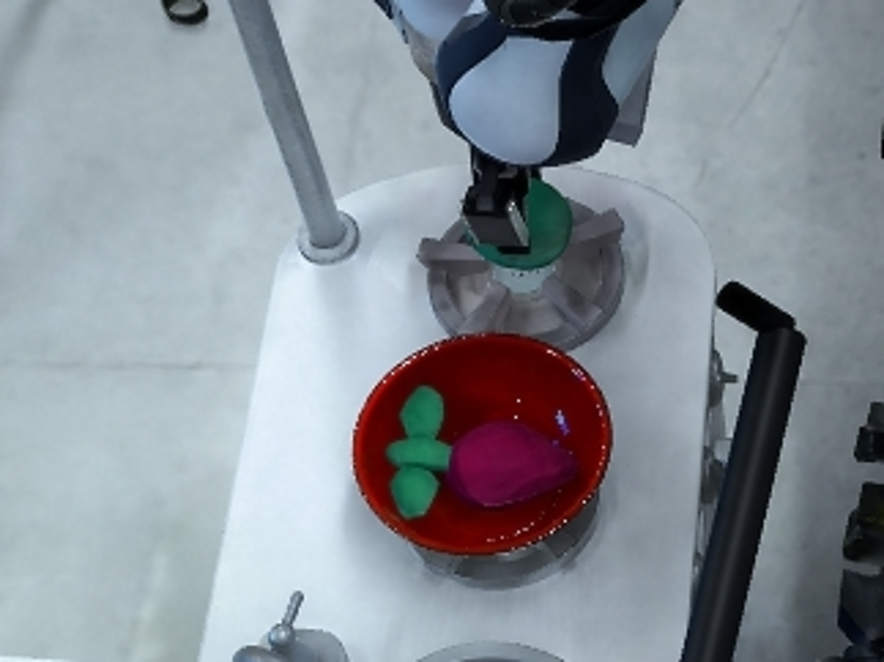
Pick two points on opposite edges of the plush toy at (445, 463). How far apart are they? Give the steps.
True span ≈ 9.4 cm
Endpoints: (394, 442), (534, 500)
Span in the image = √((534 - 394)² + (500 - 442)²) = 152 px
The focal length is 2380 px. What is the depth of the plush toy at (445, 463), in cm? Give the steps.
Distance = focal length × true span / span in the image = 2380 × 9.4 / 152 = 147.2 cm
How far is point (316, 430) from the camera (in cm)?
158.9
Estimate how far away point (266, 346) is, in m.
1.639
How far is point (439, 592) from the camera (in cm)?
149.6
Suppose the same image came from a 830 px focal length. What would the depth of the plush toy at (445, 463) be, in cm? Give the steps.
Distance = focal length × true span / span in the image = 830 × 9.4 / 152 = 51.3 cm
